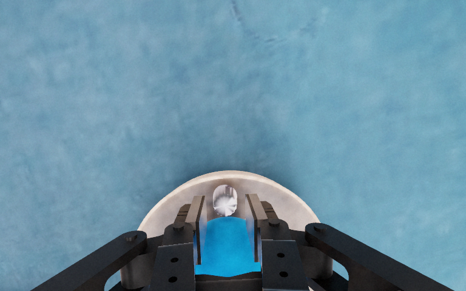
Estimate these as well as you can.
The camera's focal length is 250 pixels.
which way to nudge the arm for the spot at [189, 193], left or right

left

which way to nudge the arm for the spot at [312, 23], left or right

right

which way to nudge the arm for the spot at [300, 160], left or right

right

Do the fingers need to come up or go down in the wrist cam's view to aim at the spot at [300, 160]?

up

Given the gripper's current pointing direction, how far ahead of the fingertips is the spot at [189, 193]? I need it in centimeters. Leave out the unit.

3.0

If we only count the gripper's forward direction, how far is the spot at [312, 23] from the fingertips? I need it in centimeters. Leave out the unit.

4.8

